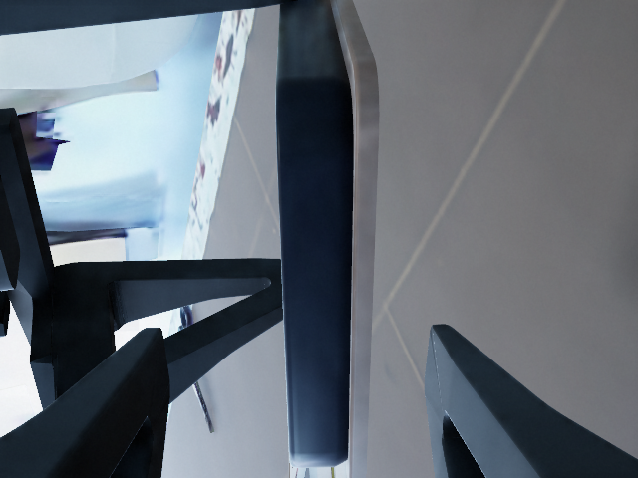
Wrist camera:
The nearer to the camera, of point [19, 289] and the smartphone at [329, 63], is the smartphone at [329, 63].
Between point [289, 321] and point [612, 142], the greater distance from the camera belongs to point [612, 142].
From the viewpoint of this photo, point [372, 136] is 10 cm away.
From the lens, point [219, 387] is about 115 cm away.
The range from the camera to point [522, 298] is 44 cm.
